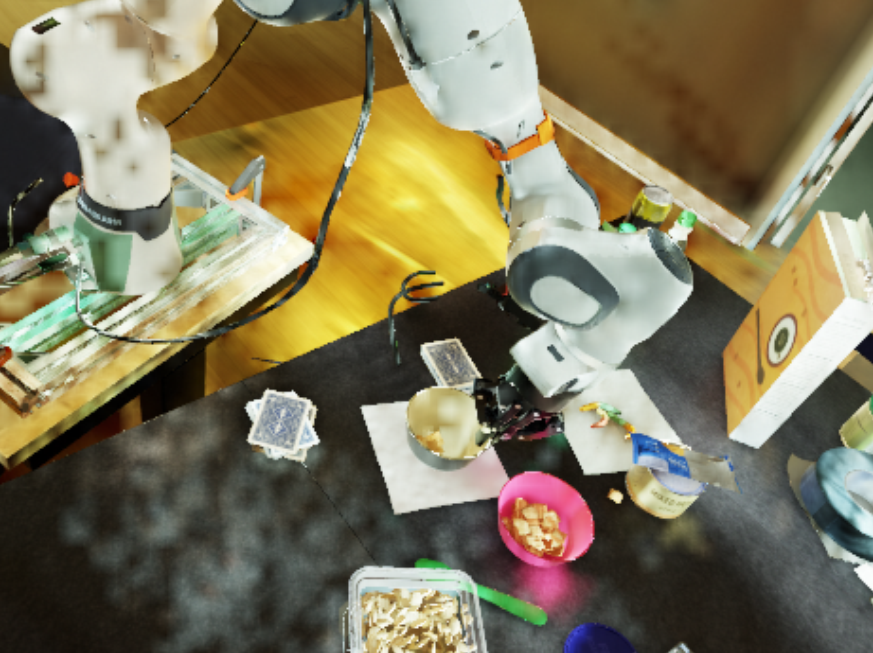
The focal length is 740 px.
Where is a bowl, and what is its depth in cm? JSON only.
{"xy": [421, 411], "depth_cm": 98.5}
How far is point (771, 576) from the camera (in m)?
0.933
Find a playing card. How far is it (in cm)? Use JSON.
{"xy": [275, 430], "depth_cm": 95.0}
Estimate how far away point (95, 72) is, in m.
0.773
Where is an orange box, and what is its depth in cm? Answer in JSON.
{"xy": [830, 282], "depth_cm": 93.4}
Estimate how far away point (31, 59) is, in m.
0.748
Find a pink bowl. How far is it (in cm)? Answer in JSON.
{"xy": [569, 508], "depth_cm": 92.9}
